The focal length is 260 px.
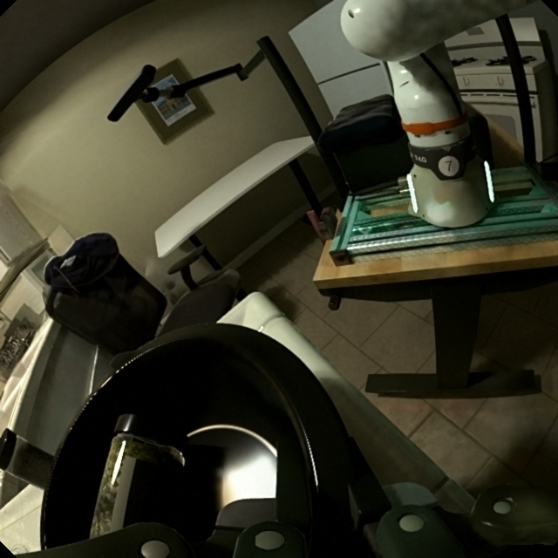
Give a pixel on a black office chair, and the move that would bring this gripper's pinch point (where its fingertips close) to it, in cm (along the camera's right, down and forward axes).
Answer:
(111, 327), offset (-79.1, 16.5, 97.1)

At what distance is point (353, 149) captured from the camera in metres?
0.551

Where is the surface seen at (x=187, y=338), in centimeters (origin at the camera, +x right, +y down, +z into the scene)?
(-4.6, 3.0, 12.4)

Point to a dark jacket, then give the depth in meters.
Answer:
(101,246), 1.020 meters

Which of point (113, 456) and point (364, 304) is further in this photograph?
point (364, 304)

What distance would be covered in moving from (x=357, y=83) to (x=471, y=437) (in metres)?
1.958

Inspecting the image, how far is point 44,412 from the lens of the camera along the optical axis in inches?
20.31

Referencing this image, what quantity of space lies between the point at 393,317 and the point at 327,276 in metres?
0.832

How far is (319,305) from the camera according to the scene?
150.6 centimetres

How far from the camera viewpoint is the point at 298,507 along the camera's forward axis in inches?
1.54

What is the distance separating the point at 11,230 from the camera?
1.004 meters

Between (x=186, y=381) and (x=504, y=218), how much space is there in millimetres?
509

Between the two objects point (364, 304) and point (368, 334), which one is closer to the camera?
point (368, 334)

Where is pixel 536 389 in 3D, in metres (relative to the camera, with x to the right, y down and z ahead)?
(0.957, 0.410, 0.581)

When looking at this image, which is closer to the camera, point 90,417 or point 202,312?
point 90,417

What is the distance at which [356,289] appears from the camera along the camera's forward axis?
0.533 m

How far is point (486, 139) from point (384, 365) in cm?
94.3

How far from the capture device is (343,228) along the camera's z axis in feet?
1.800

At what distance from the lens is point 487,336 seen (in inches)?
33.52
